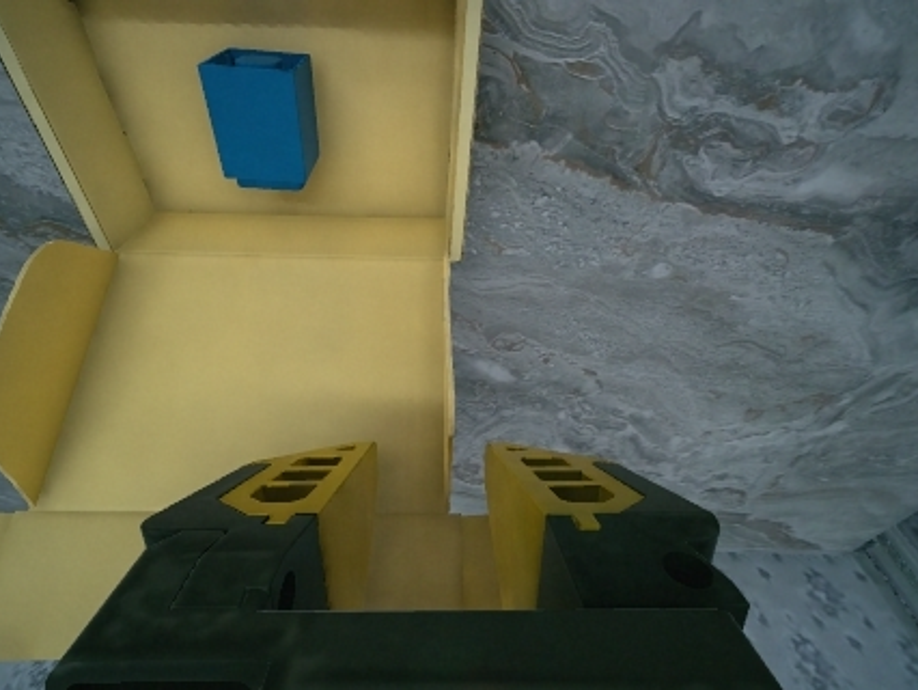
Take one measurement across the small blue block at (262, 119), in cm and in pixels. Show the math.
Actual size ≈ 4.0 cm
Edge pixels: (211, 124), (316, 114)
Apparent size = √((316 − 211)² + (124 − 114)²) = 105 px
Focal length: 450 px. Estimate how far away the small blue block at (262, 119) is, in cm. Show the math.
Depth = focal length × actual size ÷ apparent size = 450 × 4.0 ÷ 105 = 17.1 cm
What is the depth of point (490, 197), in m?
0.216
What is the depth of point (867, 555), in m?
0.525
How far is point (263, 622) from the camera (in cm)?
4.6
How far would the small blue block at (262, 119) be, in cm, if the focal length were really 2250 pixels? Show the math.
Depth = focal length × actual size ÷ apparent size = 2250 × 4.0 ÷ 105 = 85.7 cm
